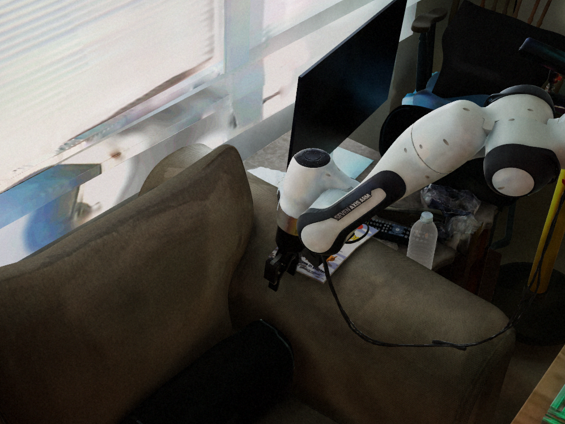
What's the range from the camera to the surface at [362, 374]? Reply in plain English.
Its depth is about 2.16 meters.
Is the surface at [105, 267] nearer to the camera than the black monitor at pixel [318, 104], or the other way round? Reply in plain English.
The surface at [105, 267] is closer.
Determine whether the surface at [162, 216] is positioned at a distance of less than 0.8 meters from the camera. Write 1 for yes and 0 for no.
0
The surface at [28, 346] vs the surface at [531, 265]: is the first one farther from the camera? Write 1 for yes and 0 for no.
0
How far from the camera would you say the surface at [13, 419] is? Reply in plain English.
Depth: 1.95 meters.
